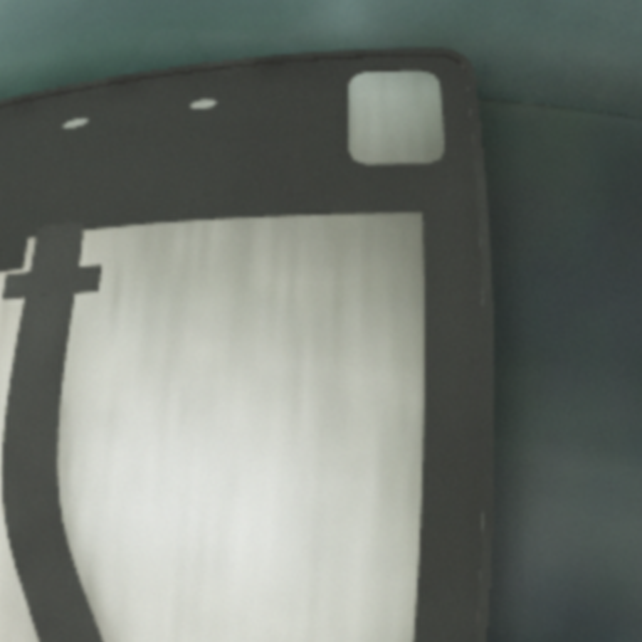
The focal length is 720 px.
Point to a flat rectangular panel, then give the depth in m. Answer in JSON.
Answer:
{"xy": [151, 418], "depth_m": 0.148}

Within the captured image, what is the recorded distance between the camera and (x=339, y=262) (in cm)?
15.4

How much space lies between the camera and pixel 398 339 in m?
0.15

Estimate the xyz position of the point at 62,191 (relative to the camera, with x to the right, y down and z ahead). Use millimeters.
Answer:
(-63, -35, 171)

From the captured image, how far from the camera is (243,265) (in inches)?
6.19

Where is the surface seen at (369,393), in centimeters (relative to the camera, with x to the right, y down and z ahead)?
(1.0, 1.4, 14.4)

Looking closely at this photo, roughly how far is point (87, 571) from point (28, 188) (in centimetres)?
9.8

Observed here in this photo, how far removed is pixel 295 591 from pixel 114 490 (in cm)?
4.4

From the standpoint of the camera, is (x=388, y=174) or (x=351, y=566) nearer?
(x=351, y=566)

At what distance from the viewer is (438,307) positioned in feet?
0.48

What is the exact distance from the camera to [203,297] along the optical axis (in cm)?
15.6

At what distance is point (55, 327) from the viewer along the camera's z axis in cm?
15.7

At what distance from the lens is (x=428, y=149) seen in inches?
6.35

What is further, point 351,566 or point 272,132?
point 272,132

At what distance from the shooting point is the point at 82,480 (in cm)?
14.5

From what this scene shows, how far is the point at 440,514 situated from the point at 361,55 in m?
0.11

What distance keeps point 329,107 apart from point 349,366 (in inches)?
2.53
